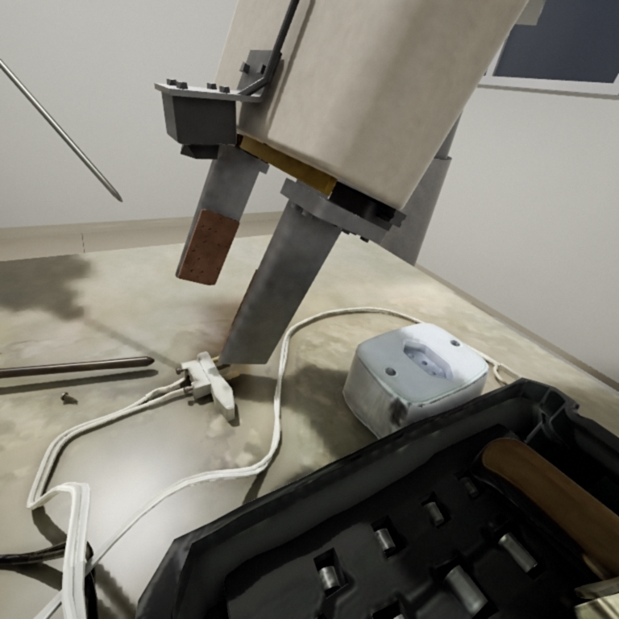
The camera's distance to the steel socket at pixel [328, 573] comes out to 142mm.
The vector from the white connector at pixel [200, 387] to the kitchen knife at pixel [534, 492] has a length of 201mm.
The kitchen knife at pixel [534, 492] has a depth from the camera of 163mm.
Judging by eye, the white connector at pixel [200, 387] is 220mm from the camera.
